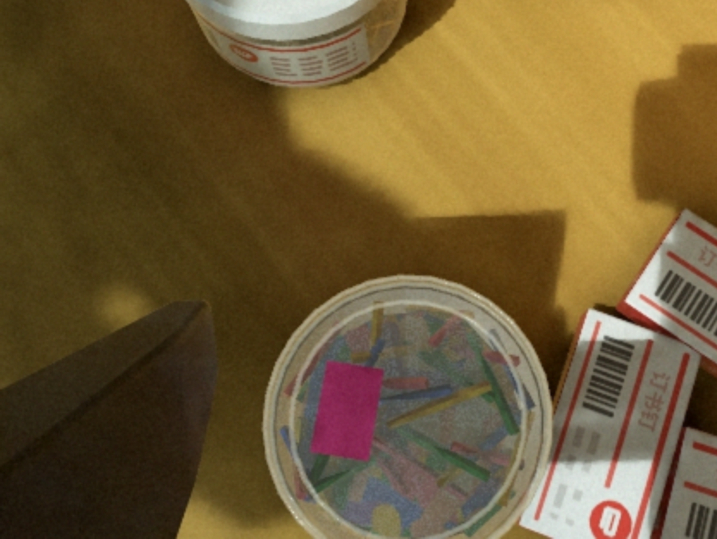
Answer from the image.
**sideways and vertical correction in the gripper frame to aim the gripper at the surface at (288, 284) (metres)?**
0.042 left / 0.040 down

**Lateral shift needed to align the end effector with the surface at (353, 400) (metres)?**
0.022 left

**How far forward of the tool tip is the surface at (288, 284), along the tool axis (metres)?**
0.099

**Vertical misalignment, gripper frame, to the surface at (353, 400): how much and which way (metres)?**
0.039 down

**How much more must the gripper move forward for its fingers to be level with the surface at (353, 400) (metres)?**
0.046

